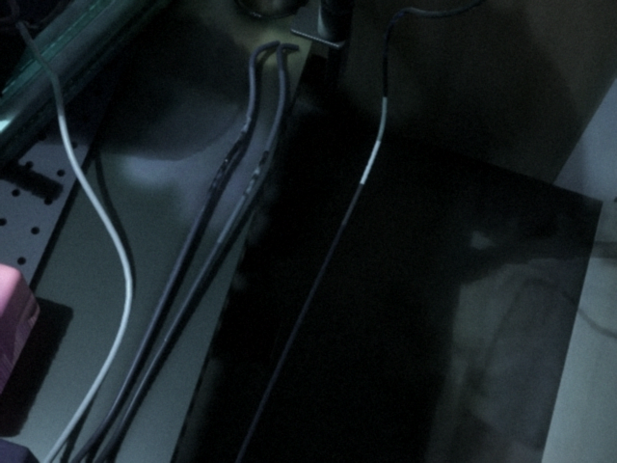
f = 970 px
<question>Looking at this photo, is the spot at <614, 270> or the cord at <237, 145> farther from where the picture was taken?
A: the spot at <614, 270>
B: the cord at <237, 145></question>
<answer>A</answer>
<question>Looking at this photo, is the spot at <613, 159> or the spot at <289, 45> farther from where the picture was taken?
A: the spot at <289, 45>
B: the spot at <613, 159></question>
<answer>B</answer>
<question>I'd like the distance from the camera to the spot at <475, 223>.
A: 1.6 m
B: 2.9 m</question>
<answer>A</answer>
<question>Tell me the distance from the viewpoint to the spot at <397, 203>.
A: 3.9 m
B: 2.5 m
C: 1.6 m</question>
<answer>C</answer>
